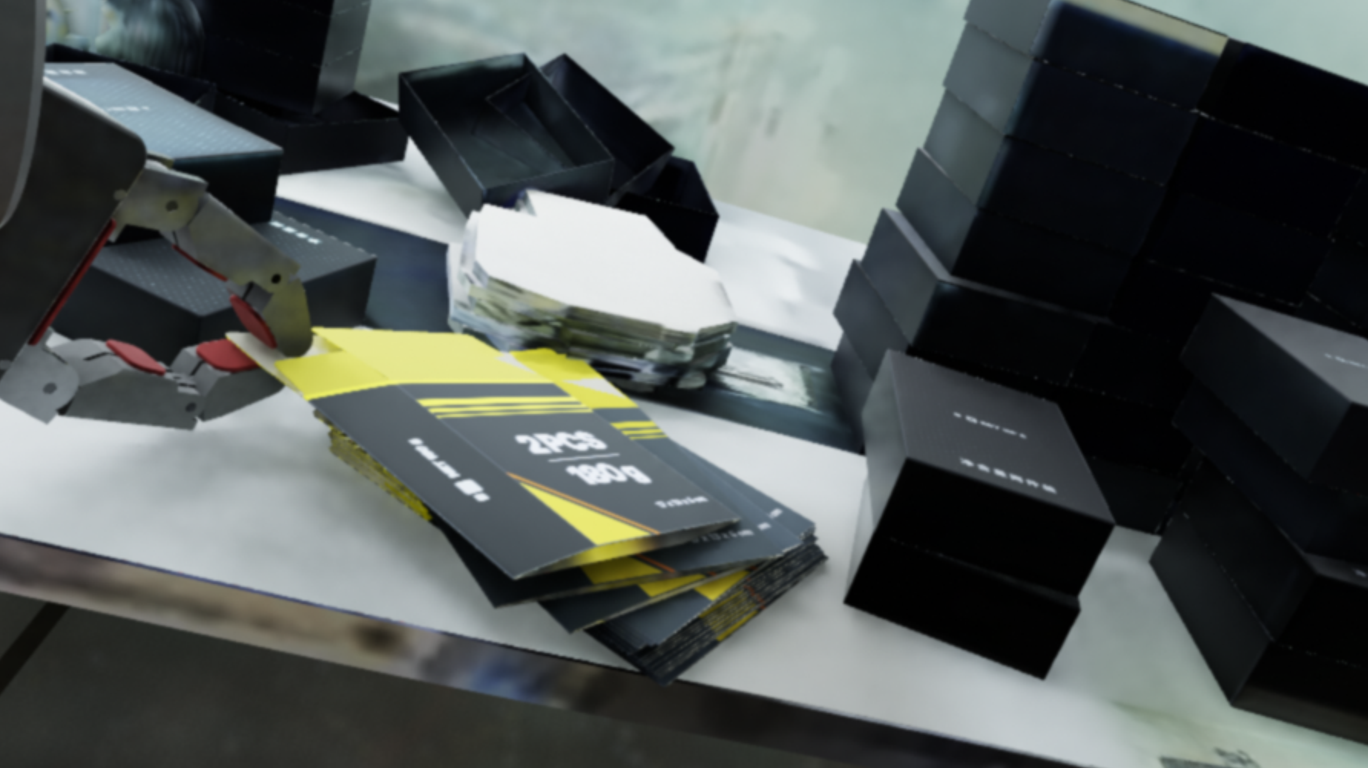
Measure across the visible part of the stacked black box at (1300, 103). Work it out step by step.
Physical span ≈ 5.4 cm
Opposite edges: (1287, 144), (1314, 66)
Apparent span = √((1314 − 1287)² + (144 − 66)²) = 83 px
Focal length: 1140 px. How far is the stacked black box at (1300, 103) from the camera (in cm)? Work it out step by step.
Depth = focal length × physical span ÷ apparent span = 1140 × 5.4 ÷ 83 = 74.2 cm
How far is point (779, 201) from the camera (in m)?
1.43
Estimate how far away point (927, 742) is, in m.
0.60
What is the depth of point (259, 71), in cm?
103.2
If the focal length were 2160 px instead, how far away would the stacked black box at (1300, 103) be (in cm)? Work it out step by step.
Depth = focal length × physical span ÷ apparent span = 2160 × 5.4 ÷ 83 = 140.5 cm
